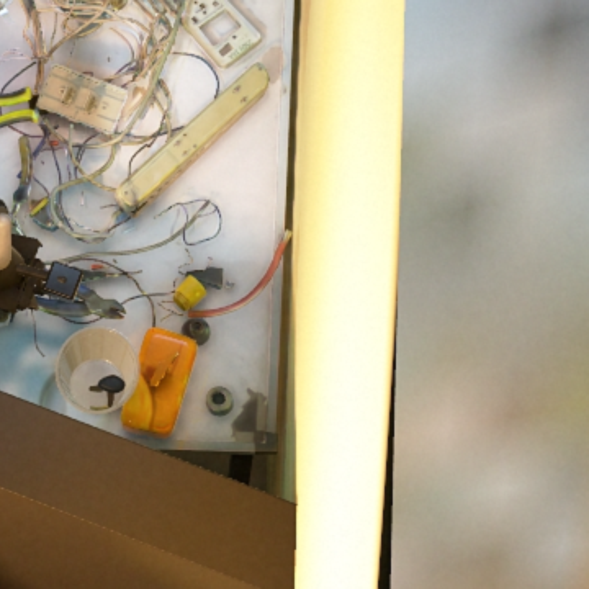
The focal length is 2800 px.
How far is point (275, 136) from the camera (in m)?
3.800
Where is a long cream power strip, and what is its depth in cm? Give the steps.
Pixel: (162, 162)
Opposite edges: (119, 209), (266, 68)
Size in the image = sqrt((266 - 119)^2 + (209 - 68)^2) = 204 px
Physical size: about 28.0 cm
Distance = focal length * physical size / size in the image = 2800 * 28.0 / 204 = 384.3 cm
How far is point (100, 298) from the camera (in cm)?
366.3
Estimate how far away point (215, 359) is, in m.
3.709
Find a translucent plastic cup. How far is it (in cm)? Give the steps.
Pixel: (76, 370)
Opposite edges: (55, 369), (140, 369)
Size in the image = 140 - 55 = 85 px
Physical size: about 11.0 cm
Distance = focal length * physical size / size in the image = 2800 * 11.0 / 85 = 362.4 cm
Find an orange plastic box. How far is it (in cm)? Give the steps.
Pixel: (174, 373)
Opposite edges: (143, 434), (174, 332)
Size in the image = sqrt((174 - 143)^2 + (434 - 332)^2) = 107 px
Physical size: about 14.2 cm
Distance = focal length * physical size / size in the image = 2800 * 14.2 / 107 = 371.6 cm
